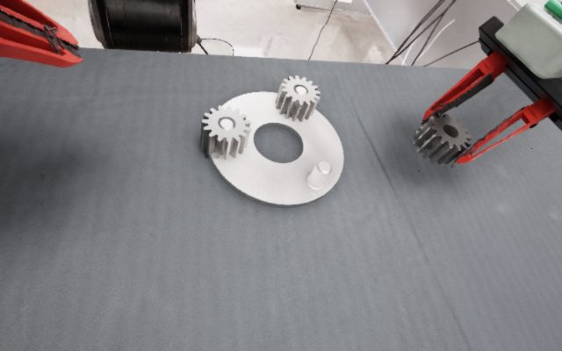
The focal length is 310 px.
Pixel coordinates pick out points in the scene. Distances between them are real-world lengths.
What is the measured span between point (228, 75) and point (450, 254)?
295 mm

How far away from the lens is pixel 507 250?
0.314 meters

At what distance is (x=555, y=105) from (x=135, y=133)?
13.23 inches

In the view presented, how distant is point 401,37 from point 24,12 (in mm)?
1527

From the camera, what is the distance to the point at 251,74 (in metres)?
0.359

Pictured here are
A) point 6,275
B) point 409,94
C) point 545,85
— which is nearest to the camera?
point 6,275

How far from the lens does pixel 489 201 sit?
34.5 centimetres

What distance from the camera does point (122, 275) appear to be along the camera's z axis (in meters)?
0.215

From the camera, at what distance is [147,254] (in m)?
0.226

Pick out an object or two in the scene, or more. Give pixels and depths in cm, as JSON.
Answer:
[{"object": "silver planetary gear", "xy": [443, 140], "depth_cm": 26.8}, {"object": "silver round plate", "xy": [315, 172], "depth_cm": 27.1}]

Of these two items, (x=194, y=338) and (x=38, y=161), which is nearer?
(x=194, y=338)

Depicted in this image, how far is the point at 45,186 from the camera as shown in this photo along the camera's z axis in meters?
0.234

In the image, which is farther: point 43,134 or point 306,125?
point 306,125

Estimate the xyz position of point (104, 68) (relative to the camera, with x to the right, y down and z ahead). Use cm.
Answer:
(-17.6, -10.7, 30.8)

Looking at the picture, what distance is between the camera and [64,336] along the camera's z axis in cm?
18.9

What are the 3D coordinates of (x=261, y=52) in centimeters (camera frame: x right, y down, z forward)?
(-11.7, -73.1, 182.7)

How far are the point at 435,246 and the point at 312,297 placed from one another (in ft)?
0.453

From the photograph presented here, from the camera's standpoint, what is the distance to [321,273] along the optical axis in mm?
252
